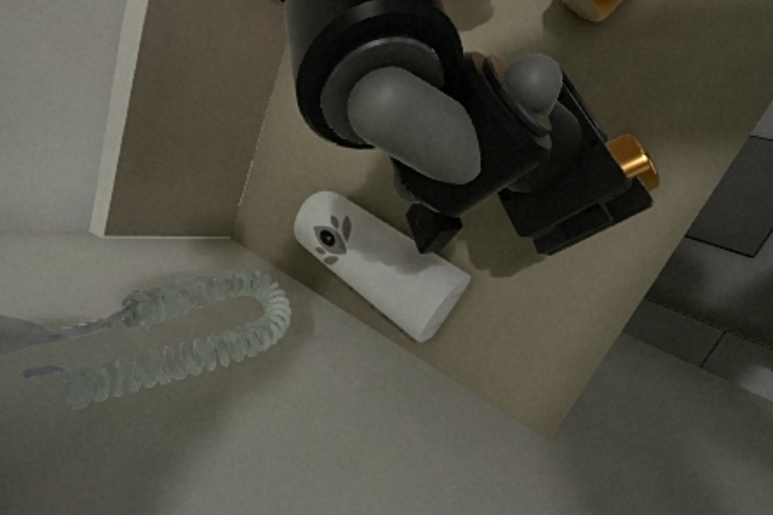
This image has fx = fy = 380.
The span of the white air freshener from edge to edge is 0.076 m.
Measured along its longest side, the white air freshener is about 0.196 m.
